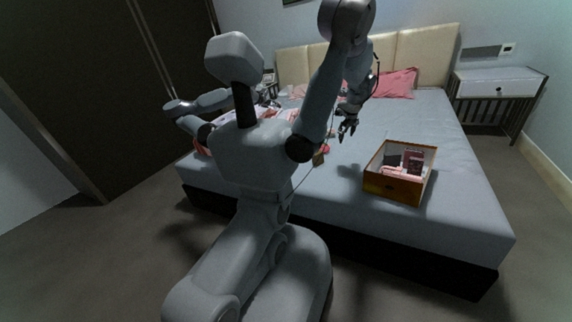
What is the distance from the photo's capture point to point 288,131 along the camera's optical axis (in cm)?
64.7

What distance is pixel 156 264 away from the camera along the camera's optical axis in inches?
47.89

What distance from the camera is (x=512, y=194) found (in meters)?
1.249

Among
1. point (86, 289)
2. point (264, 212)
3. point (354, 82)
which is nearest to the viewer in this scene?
point (354, 82)

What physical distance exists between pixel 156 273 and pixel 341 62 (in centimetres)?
144.5

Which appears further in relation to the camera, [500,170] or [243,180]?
[500,170]

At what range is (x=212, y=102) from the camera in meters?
0.989

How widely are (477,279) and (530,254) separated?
0.492m

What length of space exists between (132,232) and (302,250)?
1381mm

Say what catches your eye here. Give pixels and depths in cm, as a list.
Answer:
- pink pillow (404, 84): 179.6 cm

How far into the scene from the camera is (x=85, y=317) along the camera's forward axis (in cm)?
101.9

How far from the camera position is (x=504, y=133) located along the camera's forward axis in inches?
71.22

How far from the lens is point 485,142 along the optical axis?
1.739 metres

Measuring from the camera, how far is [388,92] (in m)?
1.851

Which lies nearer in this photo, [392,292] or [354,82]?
[354,82]

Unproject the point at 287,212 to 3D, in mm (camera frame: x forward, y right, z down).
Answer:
(851, 5, 220)

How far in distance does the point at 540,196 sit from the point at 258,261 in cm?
173.1

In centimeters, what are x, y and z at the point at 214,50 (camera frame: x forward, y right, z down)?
(57.3, -20.9, -32.1)
